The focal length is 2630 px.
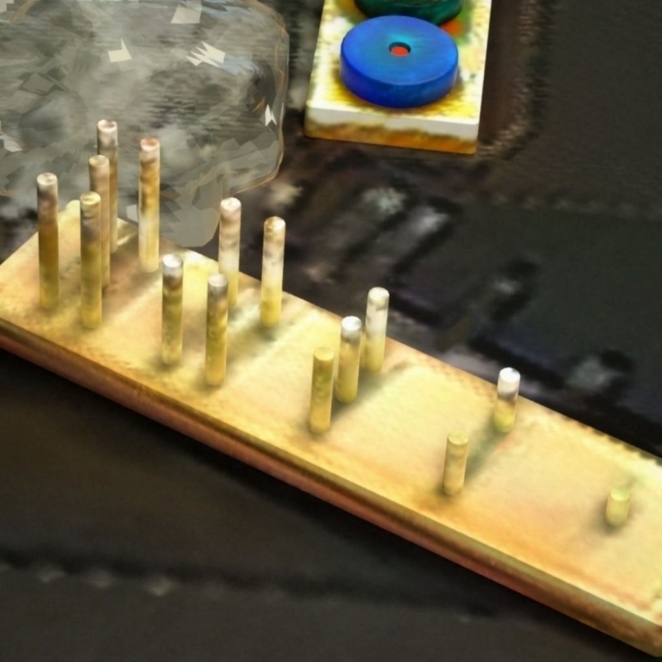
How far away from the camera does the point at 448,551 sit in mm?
677

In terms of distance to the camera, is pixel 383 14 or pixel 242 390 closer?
pixel 242 390

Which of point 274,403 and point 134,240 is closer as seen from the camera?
point 274,403

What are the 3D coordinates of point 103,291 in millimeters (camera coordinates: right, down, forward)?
(-63, -11, 731)

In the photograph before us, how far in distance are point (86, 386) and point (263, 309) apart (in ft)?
0.173

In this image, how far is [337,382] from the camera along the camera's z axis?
701mm

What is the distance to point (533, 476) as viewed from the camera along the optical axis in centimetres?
68.7

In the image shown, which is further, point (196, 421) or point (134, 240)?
point (134, 240)

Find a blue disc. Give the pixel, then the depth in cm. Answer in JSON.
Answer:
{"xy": [408, 71], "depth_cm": 79.7}

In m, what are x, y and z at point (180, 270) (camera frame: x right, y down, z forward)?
(-0.040, -0.016, 0.689)

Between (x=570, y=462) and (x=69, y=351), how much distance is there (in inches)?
5.46

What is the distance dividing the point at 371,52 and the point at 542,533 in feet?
0.637

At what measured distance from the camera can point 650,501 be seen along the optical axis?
0.682 metres

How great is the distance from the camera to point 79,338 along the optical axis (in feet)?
2.351

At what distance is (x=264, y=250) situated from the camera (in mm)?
708

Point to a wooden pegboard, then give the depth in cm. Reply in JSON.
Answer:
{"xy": [187, 308], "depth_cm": 72.8}

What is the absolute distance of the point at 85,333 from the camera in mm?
718

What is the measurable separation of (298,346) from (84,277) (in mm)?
62

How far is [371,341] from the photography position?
70.5 centimetres
